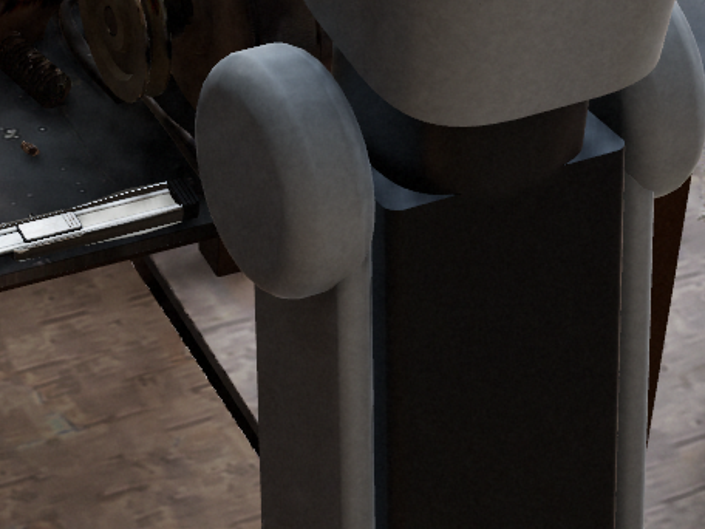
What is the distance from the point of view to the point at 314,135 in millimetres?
2202

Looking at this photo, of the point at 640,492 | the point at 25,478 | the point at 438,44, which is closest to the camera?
the point at 438,44

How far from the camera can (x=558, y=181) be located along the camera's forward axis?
227.4 cm

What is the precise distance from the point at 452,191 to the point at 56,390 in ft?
4.00

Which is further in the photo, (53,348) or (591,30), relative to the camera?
(53,348)

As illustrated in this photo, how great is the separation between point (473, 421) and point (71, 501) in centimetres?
103.6

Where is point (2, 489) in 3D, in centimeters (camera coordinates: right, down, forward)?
(-28.9, 18.5, 332.0)

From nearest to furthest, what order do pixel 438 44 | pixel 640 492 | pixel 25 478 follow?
pixel 438 44
pixel 640 492
pixel 25 478

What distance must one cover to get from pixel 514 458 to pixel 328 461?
112mm

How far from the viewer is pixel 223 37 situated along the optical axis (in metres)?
2.46

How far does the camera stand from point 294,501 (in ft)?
7.86

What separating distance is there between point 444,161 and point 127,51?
0.32 meters

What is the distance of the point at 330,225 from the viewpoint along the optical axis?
7.249ft

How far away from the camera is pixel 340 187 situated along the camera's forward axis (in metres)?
2.21

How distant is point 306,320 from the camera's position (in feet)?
7.56

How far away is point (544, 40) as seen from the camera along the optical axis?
7.010 ft

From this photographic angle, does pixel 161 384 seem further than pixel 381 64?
Yes

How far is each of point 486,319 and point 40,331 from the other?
122.1 cm

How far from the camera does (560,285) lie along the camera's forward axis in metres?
2.31

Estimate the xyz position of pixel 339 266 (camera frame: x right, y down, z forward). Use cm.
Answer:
(-0.7, 0.1, 223.3)

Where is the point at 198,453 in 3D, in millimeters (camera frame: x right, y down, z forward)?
(-129, 158, 3368)

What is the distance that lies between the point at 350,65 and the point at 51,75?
13.17 inches

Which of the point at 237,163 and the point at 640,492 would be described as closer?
the point at 237,163
